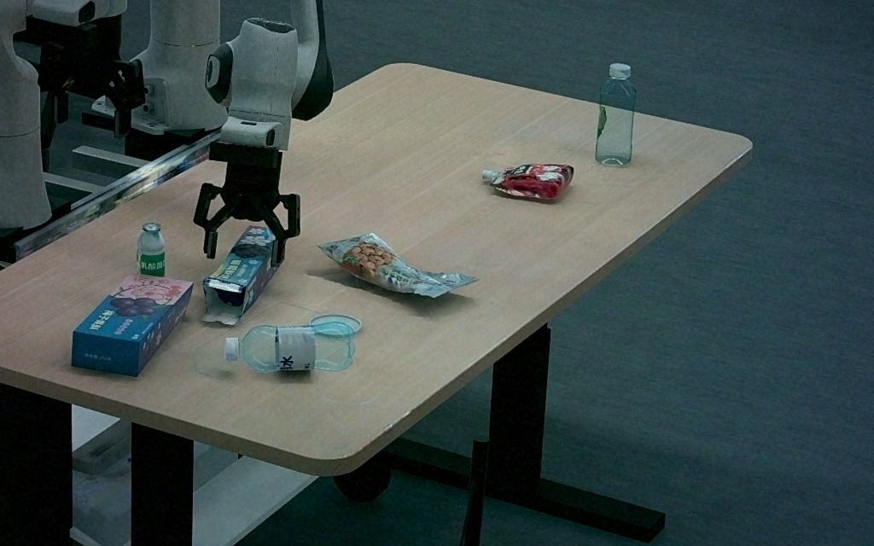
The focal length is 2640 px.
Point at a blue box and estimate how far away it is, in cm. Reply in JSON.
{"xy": [250, 270], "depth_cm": 363.8}
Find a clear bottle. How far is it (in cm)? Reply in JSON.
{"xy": [612, 129], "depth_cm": 419.1}
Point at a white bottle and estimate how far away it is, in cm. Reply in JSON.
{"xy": [148, 241], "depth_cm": 358.3}
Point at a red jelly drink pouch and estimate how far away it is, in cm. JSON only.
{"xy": [550, 186], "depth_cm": 404.1}
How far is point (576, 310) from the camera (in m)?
5.424
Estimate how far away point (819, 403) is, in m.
5.075
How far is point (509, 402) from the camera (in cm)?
457.5
